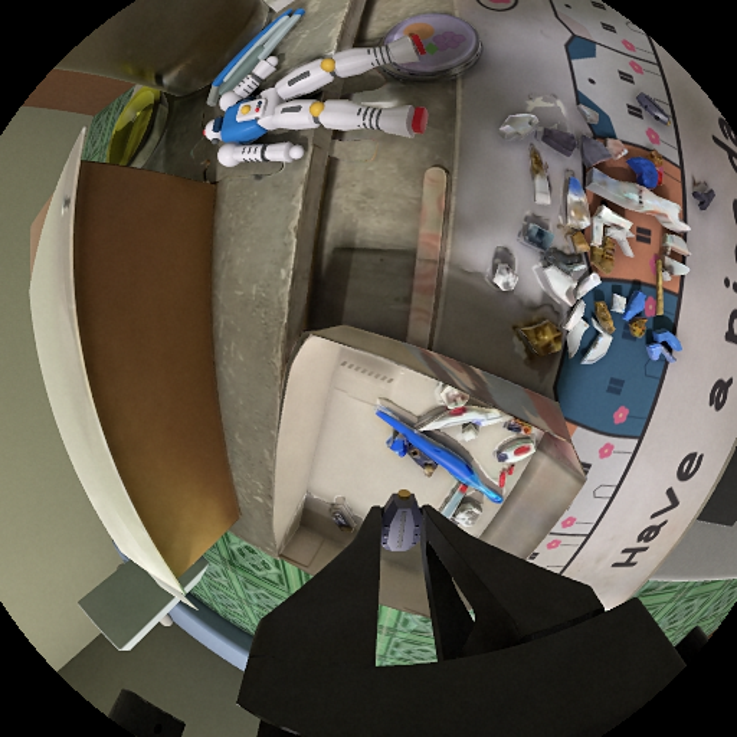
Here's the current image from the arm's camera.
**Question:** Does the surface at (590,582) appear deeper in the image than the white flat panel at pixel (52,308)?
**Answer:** yep

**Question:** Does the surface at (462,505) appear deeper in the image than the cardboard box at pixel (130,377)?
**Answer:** yep

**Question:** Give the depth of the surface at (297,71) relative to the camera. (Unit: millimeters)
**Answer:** 111

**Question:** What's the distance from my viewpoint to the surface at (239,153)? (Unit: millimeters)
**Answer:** 139

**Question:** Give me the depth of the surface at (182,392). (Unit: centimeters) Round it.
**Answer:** 18

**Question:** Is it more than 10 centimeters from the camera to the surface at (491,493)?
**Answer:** yep

